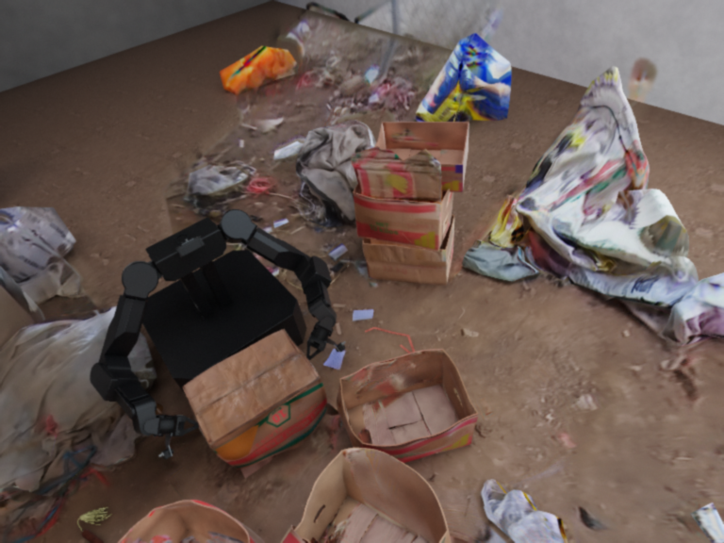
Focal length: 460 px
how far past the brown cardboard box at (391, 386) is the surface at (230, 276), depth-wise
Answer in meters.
Just about 0.38 metres.
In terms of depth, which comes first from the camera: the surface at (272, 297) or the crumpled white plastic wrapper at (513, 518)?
The crumpled white plastic wrapper at (513, 518) is closest.
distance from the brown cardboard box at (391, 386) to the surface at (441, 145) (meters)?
It comes to 1.16 metres.
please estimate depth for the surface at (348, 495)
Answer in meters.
Estimated at 1.69 metres.
